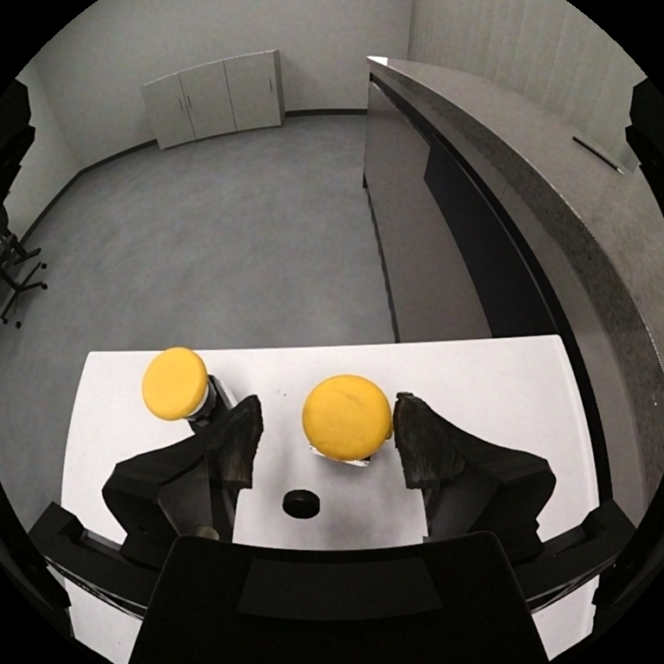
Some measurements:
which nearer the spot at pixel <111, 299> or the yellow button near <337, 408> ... The yellow button near <337, 408>
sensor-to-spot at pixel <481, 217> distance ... 35.6 centimeters
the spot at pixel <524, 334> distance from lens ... 28.1 centimeters
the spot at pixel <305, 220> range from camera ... 142.9 centimeters
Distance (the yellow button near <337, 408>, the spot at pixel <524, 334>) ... 28.7 centimeters
